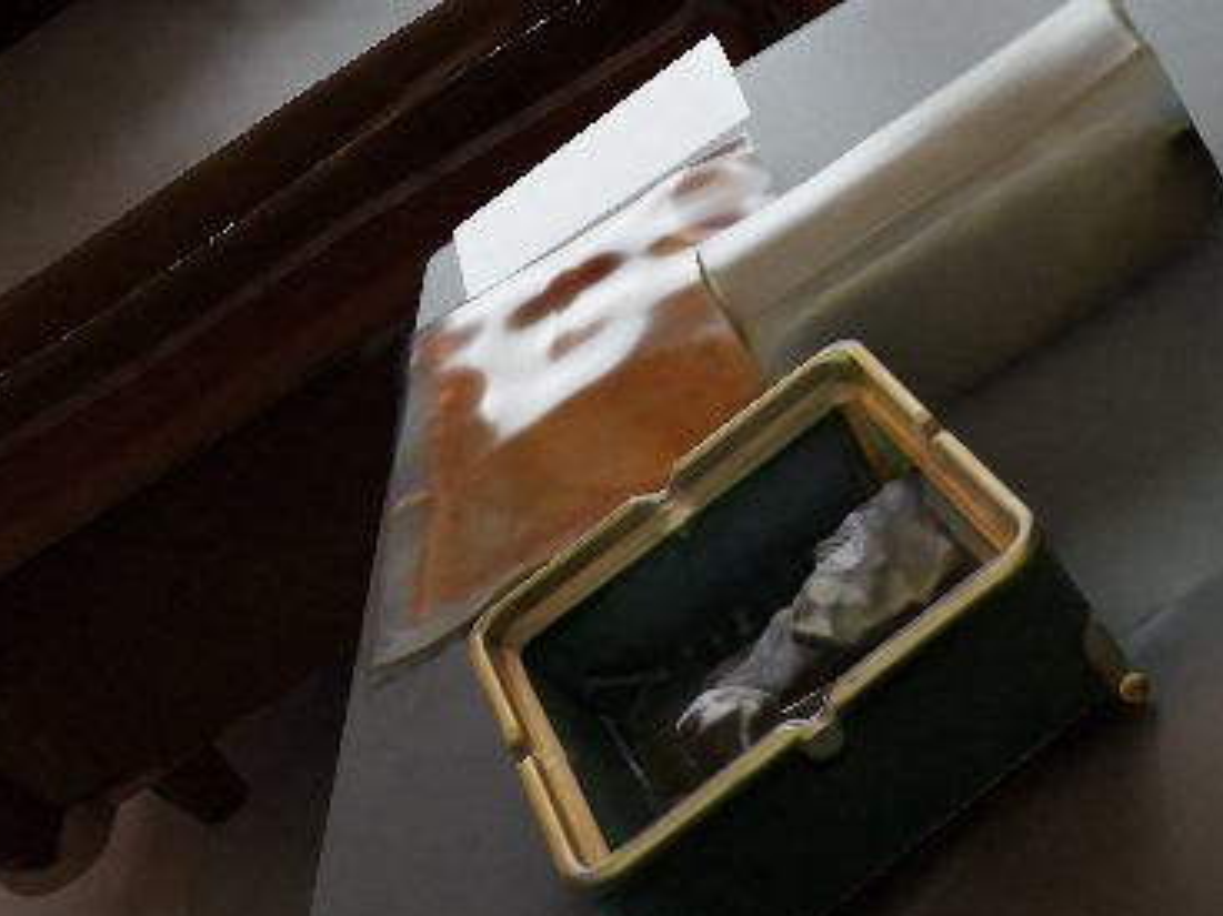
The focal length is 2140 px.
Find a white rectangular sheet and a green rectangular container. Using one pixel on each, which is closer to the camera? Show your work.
White rectangular sheet: at (691, 98), depth ~ 78.4 cm
Green rectangular container: at (591, 757), depth ~ 47.6 cm
Depths: 47.6 < 78.4
Answer: green rectangular container
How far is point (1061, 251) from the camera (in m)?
0.530
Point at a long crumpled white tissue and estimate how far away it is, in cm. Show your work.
Pixel: (898, 557)
Edge pixels: (792, 635), (940, 520)
Size in the image = sqrt((940 - 792)**2 + (635 - 520)**2) = 187 px
Physical size ~ 4.1 cm
Distance from the camera = focal length * physical size / size in the image = 2140 * 4.1 / 187 = 46.9 cm
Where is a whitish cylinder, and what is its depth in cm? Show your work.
Pixel: (928, 291)
Edge pixels: (756, 367), (1175, 90)
Size in the image = sqrt((1175 - 756)**2 + (367 - 90)**2) = 502 px
Physical size ~ 12.2 cm
Distance from the camera = focal length * physical size / size in the image = 2140 * 12.2 / 502 = 52.0 cm
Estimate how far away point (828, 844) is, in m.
0.421
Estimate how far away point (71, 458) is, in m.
1.233
